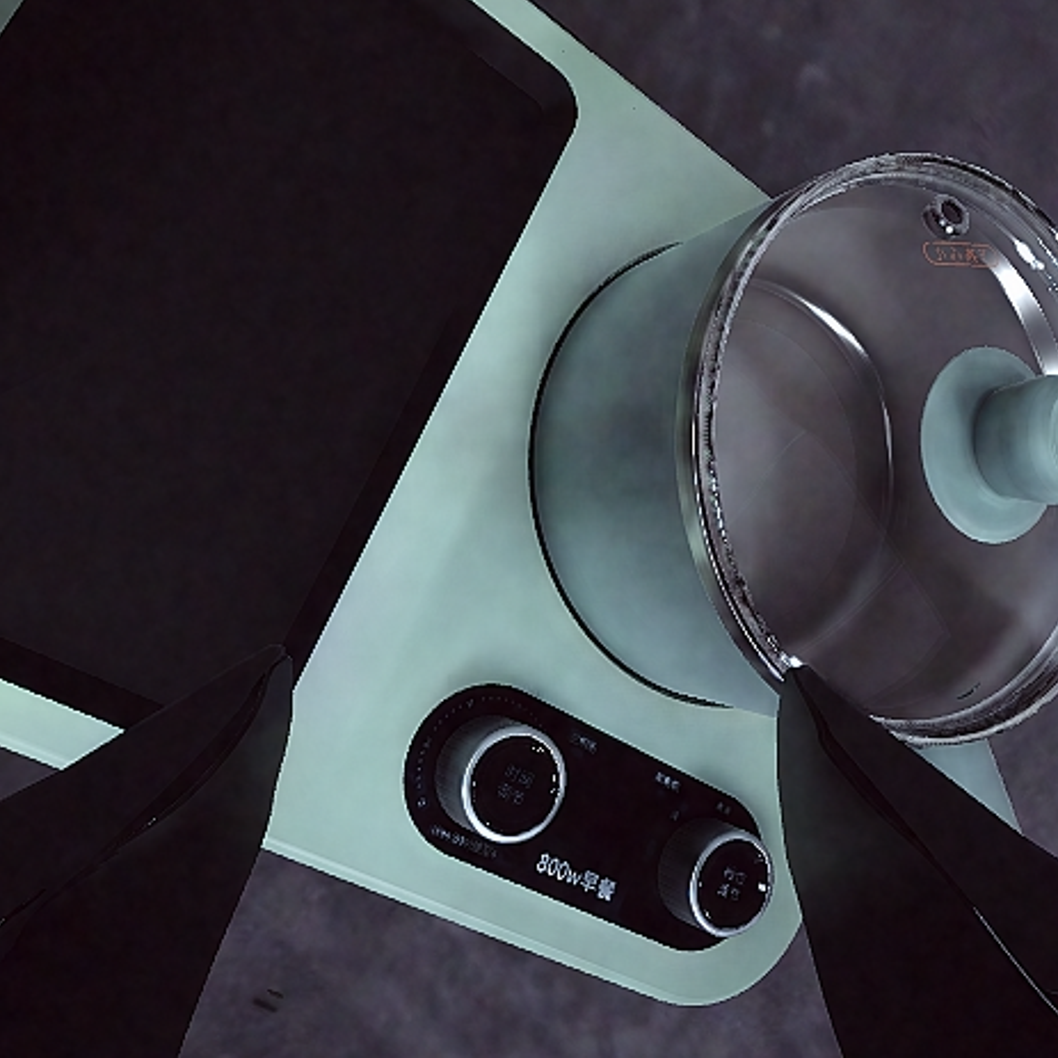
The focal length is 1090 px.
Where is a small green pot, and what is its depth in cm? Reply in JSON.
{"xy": [645, 522], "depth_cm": 27.9}
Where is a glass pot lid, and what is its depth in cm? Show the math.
Pixel: (853, 508)
Edge pixels: (918, 153), (918, 744)
Size in the image = 744 - 153 = 591 px
Actual size ≈ 15.4 cm
Distance = focal length × actual size / size in the image = 1090 × 15.4 / 591 = 28.4 cm
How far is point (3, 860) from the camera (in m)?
0.081
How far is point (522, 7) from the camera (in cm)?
33.6
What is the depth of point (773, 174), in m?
0.452
